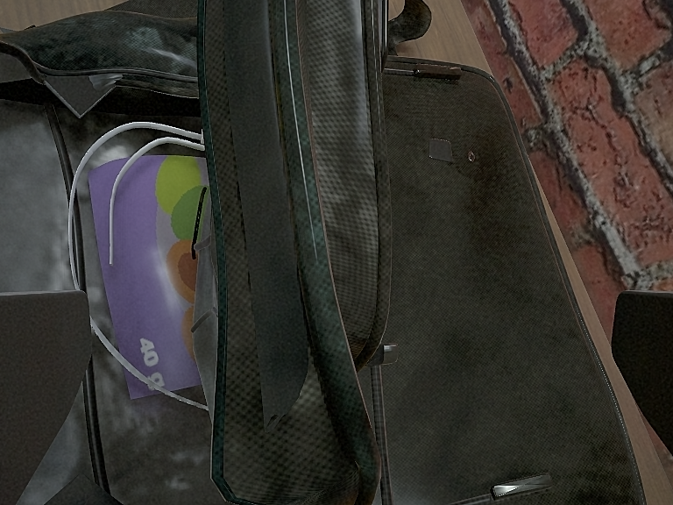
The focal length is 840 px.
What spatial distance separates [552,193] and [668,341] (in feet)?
2.232

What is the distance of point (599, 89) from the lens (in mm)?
723

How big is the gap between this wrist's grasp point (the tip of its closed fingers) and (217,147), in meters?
0.059

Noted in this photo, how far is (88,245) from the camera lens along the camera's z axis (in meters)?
0.428

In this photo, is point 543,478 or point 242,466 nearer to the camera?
point 242,466

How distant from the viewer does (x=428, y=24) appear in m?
0.725

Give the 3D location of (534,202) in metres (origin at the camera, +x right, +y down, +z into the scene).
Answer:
(0.107, -0.027, 0.459)

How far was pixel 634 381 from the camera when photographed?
0.122 m

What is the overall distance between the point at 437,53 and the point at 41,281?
48.1cm

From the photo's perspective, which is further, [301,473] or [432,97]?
[432,97]

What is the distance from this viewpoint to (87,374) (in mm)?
392

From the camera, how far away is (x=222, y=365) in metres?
0.162

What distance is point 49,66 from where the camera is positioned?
0.433 m

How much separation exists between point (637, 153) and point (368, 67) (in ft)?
1.878

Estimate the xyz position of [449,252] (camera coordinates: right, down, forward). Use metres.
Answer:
(0.056, 0.000, 0.421)

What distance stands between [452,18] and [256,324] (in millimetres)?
706

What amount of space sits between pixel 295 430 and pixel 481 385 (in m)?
0.242

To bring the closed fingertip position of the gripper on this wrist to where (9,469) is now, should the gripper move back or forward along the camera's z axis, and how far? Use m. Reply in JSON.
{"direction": "back", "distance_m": 0.030}

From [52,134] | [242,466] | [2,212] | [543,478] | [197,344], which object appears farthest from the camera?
[52,134]

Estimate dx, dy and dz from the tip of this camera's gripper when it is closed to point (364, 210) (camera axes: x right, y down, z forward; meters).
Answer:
(0.004, -0.019, 0.057)

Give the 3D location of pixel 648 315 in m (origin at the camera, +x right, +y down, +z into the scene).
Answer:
(0.043, 0.009, 0.117)

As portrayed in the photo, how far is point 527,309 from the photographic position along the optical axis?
413 millimetres

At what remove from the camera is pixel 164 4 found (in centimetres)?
58.5

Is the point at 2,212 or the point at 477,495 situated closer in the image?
the point at 477,495

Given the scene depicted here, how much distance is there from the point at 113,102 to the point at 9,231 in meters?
0.151

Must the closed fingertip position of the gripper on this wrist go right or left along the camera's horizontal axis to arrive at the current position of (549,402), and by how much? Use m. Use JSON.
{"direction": "right", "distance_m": 0.095}

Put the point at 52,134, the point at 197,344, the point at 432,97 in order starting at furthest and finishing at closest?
the point at 432,97 → the point at 52,134 → the point at 197,344
